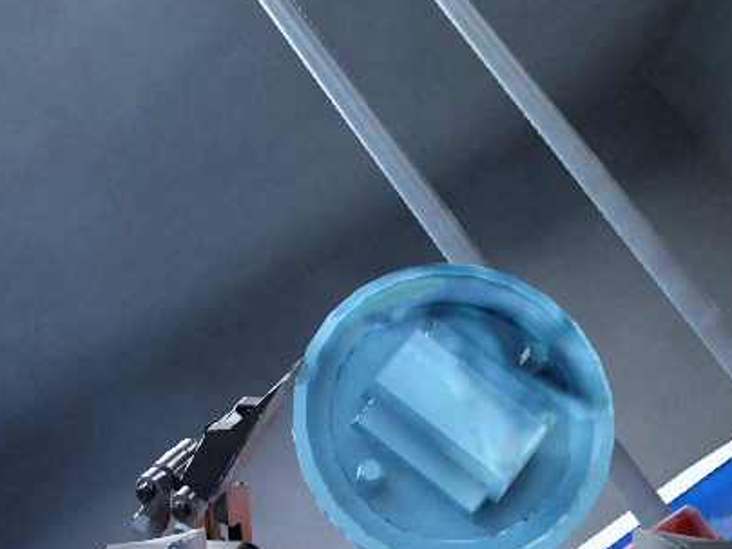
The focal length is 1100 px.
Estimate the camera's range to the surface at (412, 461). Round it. 30 cm
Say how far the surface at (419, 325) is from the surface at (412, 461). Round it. 4 cm
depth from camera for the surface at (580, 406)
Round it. 31 cm
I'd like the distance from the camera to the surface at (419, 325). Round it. 32 cm
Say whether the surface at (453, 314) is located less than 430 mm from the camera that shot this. yes
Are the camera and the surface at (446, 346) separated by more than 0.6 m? no
